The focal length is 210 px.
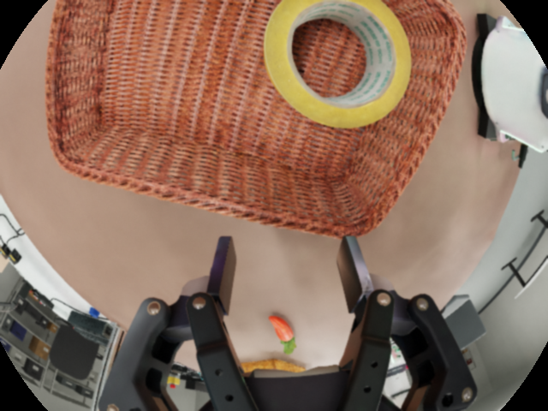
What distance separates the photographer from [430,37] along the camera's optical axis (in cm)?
10.2

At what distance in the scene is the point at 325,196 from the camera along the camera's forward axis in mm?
205

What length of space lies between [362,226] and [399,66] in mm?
145

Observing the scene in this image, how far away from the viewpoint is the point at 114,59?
0.412 feet

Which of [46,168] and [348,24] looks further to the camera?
[46,168]

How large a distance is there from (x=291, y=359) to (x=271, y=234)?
697 millimetres

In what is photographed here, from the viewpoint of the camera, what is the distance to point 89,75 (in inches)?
4.69

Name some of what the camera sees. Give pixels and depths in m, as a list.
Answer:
- orange carrot [278,324]: 0.389 m
- yellow tape roll [388,30]: 0.096 m
- reddish brown basket [211,60]: 0.146 m

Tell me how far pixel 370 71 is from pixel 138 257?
40.2 cm

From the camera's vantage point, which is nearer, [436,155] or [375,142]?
[375,142]

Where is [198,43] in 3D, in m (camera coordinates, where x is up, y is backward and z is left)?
(0.140, -0.135, 0.065)

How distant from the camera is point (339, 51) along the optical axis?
0.144 meters

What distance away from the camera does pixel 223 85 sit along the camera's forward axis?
162mm

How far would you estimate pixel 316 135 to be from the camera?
0.623 ft

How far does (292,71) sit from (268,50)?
0.068ft

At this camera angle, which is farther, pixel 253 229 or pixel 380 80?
pixel 253 229

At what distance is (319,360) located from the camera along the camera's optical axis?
72.5 centimetres

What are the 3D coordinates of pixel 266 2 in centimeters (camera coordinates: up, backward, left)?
(17.0, -11.8, 0.6)
